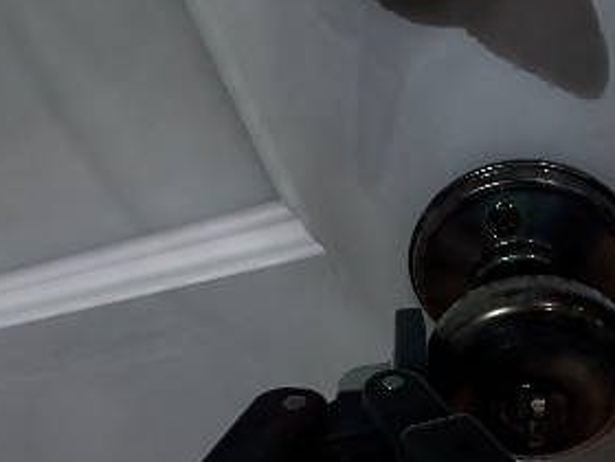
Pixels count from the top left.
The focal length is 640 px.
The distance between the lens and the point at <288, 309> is 8.6 in.
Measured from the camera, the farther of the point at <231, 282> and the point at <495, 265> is the point at <231, 282>.
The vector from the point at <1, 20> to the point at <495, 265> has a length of 6.3 in.
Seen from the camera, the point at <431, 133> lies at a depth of 6.9 in.
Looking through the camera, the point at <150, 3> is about 7.8 in away.
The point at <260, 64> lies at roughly 7.0 in from the camera.
